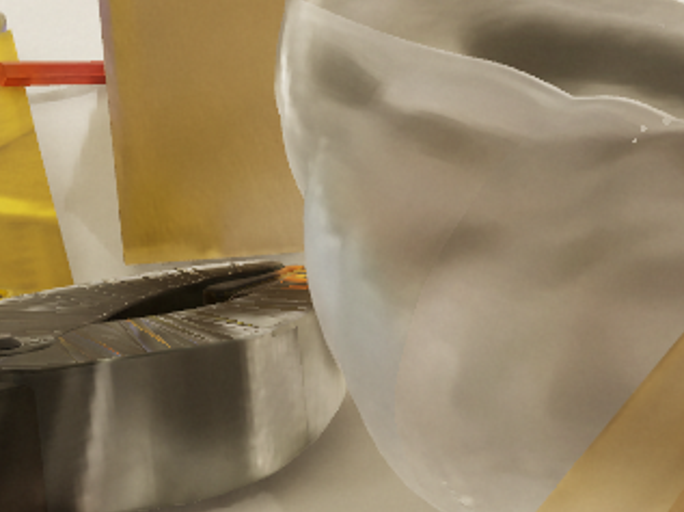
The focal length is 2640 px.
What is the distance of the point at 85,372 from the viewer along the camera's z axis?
447mm

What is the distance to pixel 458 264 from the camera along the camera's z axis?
0.39m

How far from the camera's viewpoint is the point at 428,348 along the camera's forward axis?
0.39 metres

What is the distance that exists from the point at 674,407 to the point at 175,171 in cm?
38.6

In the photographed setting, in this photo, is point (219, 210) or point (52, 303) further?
point (219, 210)

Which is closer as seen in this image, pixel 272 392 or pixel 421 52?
pixel 421 52

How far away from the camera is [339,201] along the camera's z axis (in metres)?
0.42

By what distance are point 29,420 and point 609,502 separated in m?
0.25

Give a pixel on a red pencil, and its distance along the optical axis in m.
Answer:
(11, 78), 0.783 m

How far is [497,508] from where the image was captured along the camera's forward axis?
1.298ft

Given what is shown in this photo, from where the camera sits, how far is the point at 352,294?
405 mm

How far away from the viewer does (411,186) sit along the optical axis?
40.8cm

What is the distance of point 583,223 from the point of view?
384 millimetres

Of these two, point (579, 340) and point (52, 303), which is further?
point (52, 303)

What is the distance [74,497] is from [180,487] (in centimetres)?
1.9

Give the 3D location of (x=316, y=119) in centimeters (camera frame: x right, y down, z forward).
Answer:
(-0.4, -2.2, 42.9)

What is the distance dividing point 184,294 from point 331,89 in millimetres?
88

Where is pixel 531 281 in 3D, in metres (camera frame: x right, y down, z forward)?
(0.027, 0.004, 0.382)
